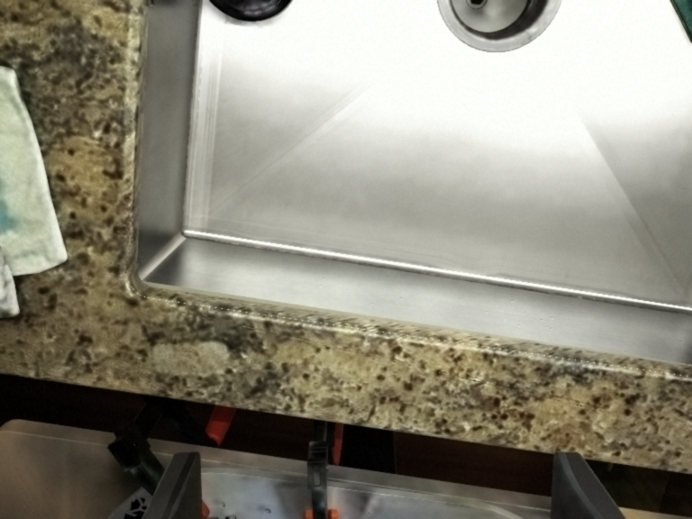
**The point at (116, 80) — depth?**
44.4 centimetres

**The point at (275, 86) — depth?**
59.4 centimetres

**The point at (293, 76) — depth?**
59.1 centimetres

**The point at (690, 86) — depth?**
58.3 centimetres

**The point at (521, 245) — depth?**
63.1 centimetres

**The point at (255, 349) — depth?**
50.2 centimetres

